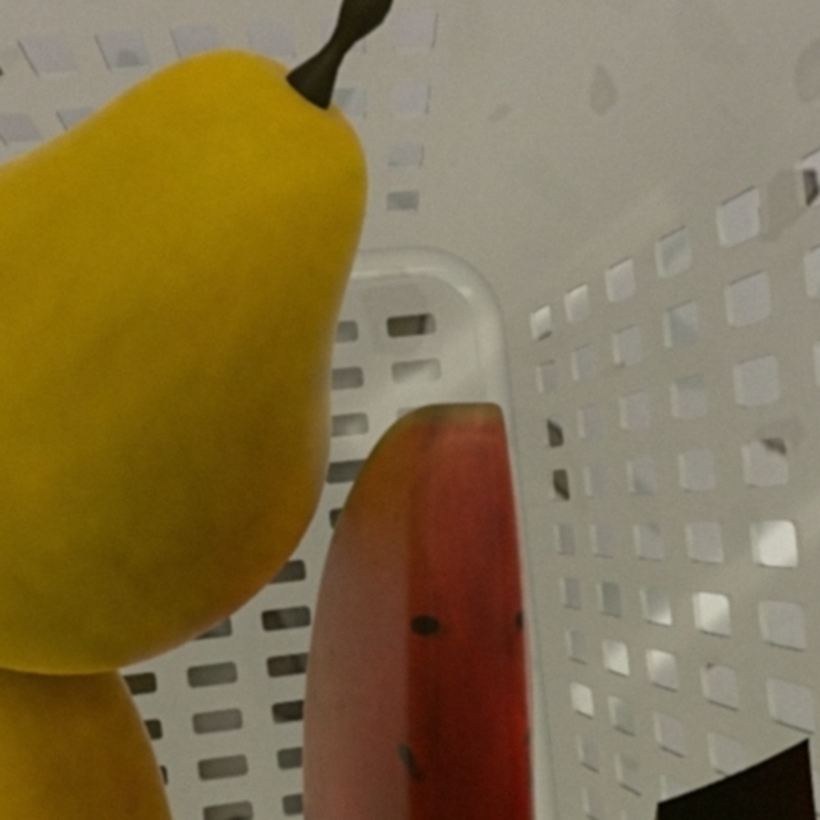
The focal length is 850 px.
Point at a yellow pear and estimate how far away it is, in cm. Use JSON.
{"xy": [54, 368], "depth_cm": 9.5}
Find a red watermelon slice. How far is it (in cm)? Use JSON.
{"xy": [412, 785], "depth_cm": 11.4}
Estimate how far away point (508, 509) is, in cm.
11.2
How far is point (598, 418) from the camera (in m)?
0.19
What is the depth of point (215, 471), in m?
0.11
